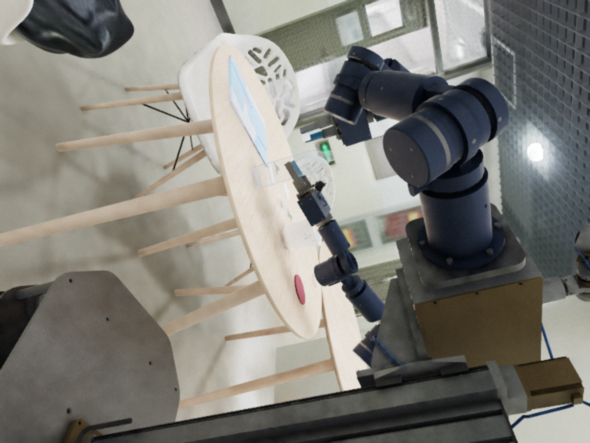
- the point at (159, 438) depth value: 0.768 m
- depth of the clear water bottle at pixel (272, 171): 1.123 m
- the point at (81, 108) z distance from camera: 1.809 m
- additional distance the point at (336, 324) beyond the light blue thin booklet at pixel (243, 110): 0.585 m
- farther target (the point at (546, 292), the point at (438, 154)): the point at (546, 292)
- distant one of the point at (456, 428), the point at (581, 279): the point at (581, 279)
- Euclidean the point at (438, 154)–the clear water bottle at pixel (272, 171): 0.624 m
